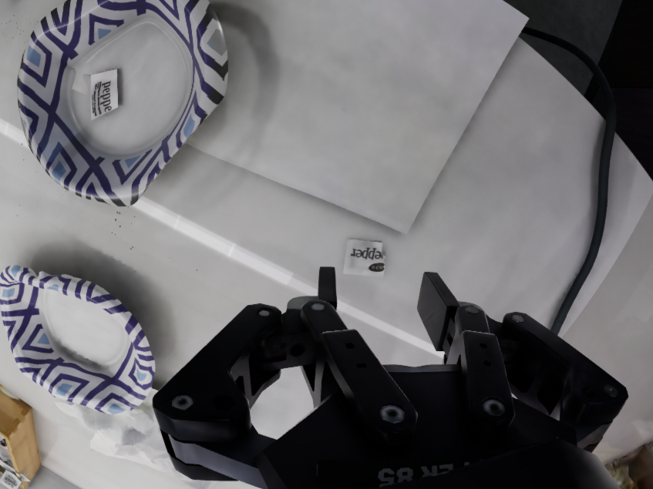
The gap between the jaw tips and the small pepper packet at (356, 251) is about 2.6 in.
To face the purple patterned paper bowl at (84, 356) head-on, the arm should shift in its camera frame down.
In the wrist view, the vertical jog that puts the tool tip in line with the white paper sheet at (314, 95) is 3.7 in up.
